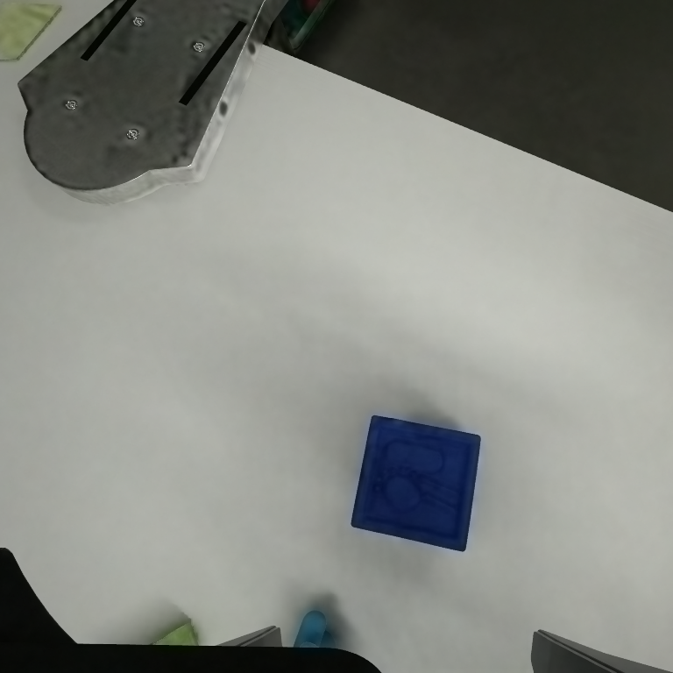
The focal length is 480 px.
Say whether the blue block near (432, 505) is less than 4 centimetres from the pincer tips.
Options: No | Yes

No

Say whether the spot at (315, 557) is less than 11 centimetres from the pincer tips.
Options: No | Yes

No

